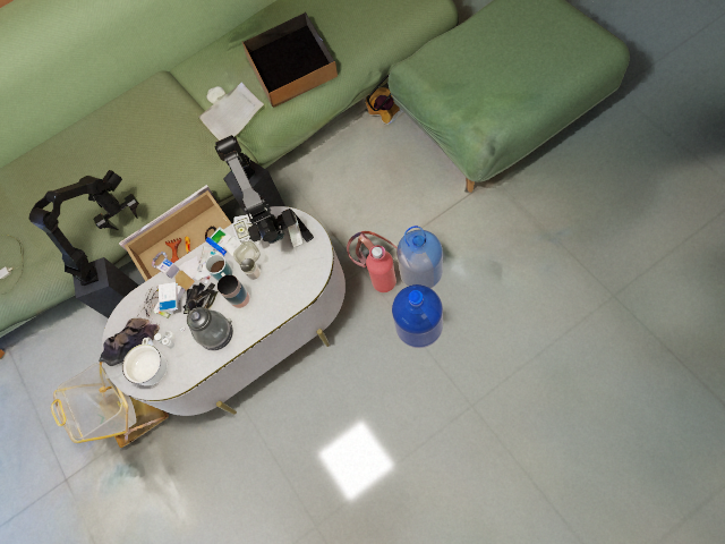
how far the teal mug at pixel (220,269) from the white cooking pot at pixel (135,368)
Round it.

48 cm

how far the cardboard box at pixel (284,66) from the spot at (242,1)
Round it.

44 cm

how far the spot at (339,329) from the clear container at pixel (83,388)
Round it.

109 cm

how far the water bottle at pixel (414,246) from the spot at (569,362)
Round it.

82 cm

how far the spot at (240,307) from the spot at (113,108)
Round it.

130 cm

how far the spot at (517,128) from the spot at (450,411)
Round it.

124 cm

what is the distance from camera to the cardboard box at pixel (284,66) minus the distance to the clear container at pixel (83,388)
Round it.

37 cm

